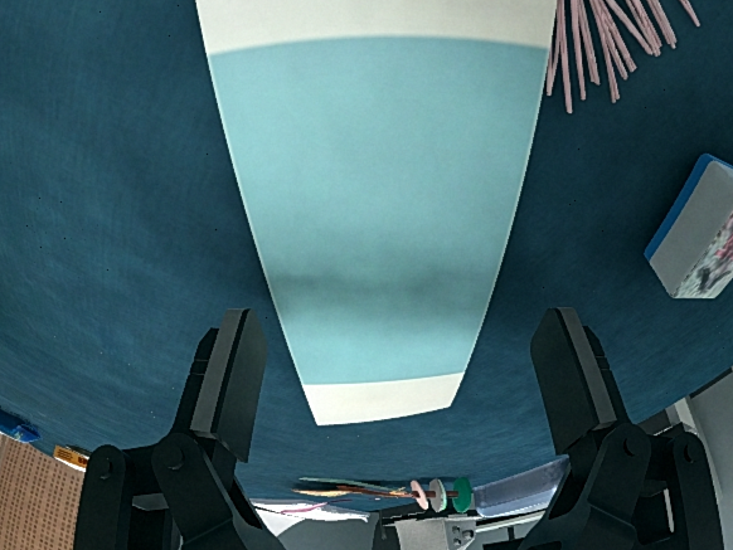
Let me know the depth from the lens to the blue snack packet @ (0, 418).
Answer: Approximately 29.9 centimeters.
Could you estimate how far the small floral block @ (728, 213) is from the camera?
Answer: Approximately 6.1 centimeters.
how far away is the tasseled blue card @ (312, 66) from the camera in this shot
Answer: Approximately 6.1 centimeters.
